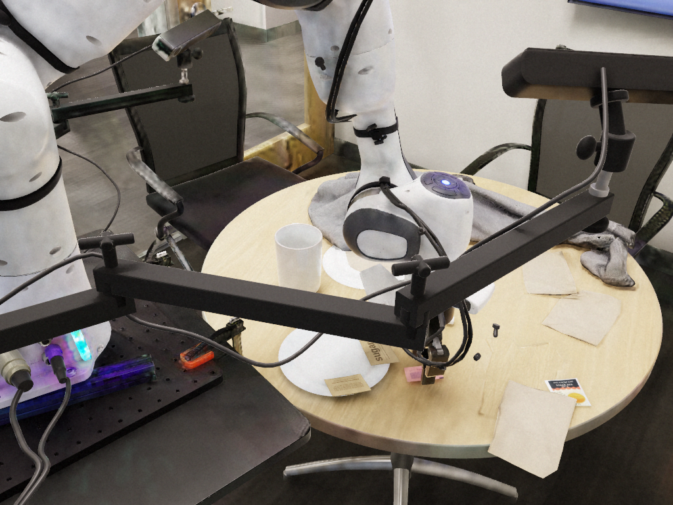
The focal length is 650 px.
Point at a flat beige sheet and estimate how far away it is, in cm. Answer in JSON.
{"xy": [535, 425], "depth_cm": 99.0}
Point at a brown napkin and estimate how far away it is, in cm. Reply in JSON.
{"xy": [590, 308], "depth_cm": 123.4}
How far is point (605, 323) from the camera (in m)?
1.196
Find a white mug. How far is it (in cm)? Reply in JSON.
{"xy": [290, 263], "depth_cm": 118.5}
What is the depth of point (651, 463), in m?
1.828
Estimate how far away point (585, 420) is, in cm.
100.3
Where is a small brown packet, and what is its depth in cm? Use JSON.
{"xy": [352, 384], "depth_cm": 103.7}
